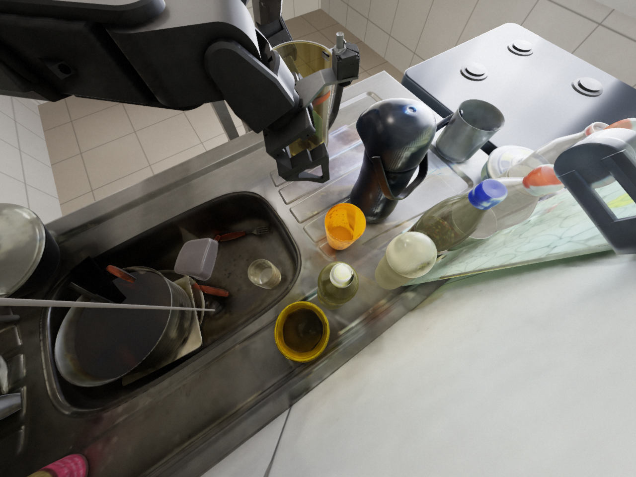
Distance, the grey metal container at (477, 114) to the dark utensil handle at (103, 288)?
41 in
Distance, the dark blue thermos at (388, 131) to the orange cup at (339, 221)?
9 in
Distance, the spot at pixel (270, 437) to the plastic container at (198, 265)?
18 in
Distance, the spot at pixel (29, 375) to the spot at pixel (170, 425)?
12 in
